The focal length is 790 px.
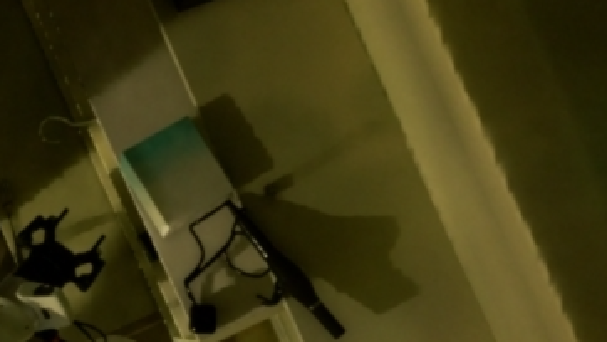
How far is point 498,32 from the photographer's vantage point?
3.182 feet

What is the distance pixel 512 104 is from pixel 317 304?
1.251 feet

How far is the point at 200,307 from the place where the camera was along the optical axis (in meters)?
1.165

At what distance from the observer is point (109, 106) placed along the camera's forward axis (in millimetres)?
1231

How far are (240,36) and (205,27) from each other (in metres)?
0.055

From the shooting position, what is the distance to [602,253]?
94.4cm

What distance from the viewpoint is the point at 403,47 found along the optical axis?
1.174 meters

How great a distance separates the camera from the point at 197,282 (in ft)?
3.990

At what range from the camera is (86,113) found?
1401 millimetres

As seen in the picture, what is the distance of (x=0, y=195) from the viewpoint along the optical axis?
4.975ft

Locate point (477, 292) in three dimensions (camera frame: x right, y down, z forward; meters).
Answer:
(0.268, 0.189, 1.241)

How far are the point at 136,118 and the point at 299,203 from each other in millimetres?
291

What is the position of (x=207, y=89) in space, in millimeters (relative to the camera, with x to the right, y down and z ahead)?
(-145, -120, 1188)

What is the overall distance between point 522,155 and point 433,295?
1.010 feet
